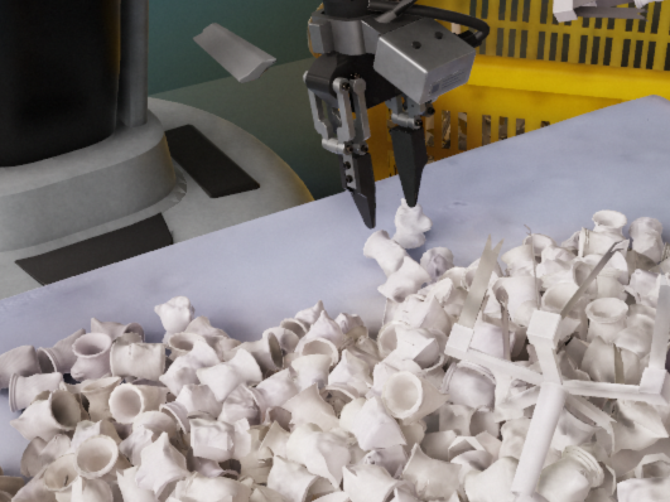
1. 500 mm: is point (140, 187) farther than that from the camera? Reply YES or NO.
YES
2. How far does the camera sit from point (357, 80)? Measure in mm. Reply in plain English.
About 694 mm.
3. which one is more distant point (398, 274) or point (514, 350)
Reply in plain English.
That's point (398, 274).
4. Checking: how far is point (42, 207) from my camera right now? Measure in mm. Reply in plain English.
Its depth is about 1086 mm.
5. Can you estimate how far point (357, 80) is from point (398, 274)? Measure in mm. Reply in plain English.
It's about 139 mm.
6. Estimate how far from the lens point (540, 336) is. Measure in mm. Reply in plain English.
It's 488 mm away.
